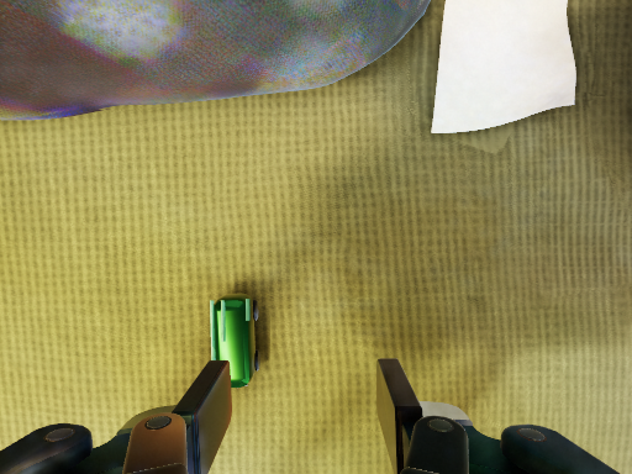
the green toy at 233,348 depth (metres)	0.24
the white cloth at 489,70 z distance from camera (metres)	0.26
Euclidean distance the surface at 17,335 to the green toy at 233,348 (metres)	0.16
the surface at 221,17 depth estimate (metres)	0.19
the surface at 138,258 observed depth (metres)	0.27
